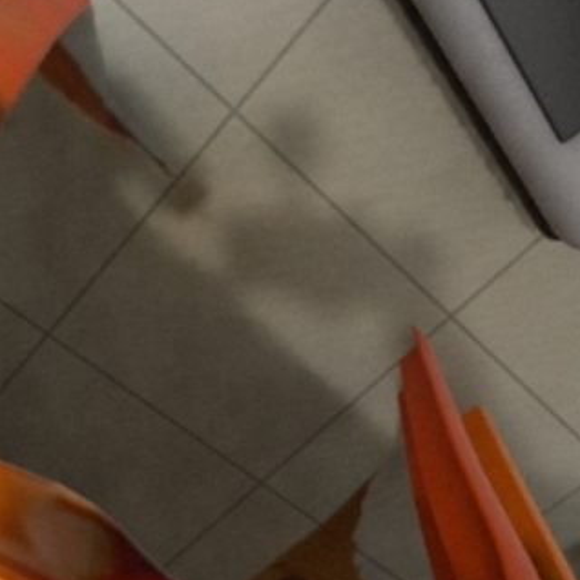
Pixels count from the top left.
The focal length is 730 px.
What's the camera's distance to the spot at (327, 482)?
approximately 1093 millimetres
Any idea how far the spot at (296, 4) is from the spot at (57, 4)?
approximately 259 millimetres
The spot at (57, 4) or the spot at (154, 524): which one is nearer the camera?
the spot at (57, 4)
